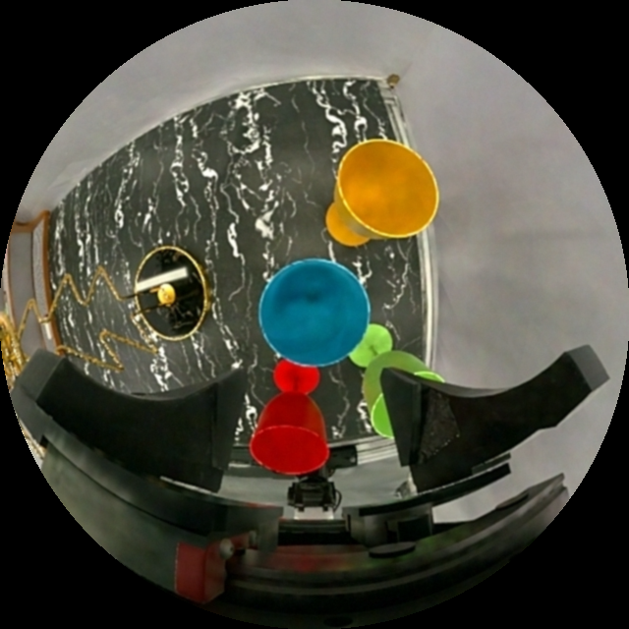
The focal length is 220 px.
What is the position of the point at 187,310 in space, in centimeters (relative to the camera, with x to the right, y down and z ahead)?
(-20.2, -0.7, 30.4)

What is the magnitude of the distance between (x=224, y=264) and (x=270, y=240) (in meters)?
0.08

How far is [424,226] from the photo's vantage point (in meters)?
0.14

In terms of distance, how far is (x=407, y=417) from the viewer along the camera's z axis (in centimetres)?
9.0

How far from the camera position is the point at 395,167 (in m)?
0.16

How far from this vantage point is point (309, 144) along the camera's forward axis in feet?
0.87

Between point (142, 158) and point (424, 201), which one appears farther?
point (142, 158)

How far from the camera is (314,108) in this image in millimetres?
246

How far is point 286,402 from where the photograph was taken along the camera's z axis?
22.6 cm

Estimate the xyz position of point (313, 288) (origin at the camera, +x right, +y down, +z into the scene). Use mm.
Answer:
(-2, -31, 259)

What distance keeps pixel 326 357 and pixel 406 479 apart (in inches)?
22.57

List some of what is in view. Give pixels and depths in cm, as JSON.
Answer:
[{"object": "blue wine glass", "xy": [321, 302], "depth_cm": 25.6}, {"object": "red wine glass", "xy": [300, 438], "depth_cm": 25.8}, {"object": "yellow orange wine glass", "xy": [379, 189], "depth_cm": 20.6}, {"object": "gold wine glass rack", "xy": [171, 273], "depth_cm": 28.9}]

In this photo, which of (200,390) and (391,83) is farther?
(391,83)

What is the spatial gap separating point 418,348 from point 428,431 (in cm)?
30.6

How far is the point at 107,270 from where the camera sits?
11.77 inches

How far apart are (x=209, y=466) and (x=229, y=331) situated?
280 mm

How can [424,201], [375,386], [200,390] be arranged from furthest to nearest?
[375,386]
[424,201]
[200,390]

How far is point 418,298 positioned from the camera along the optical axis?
1.079ft
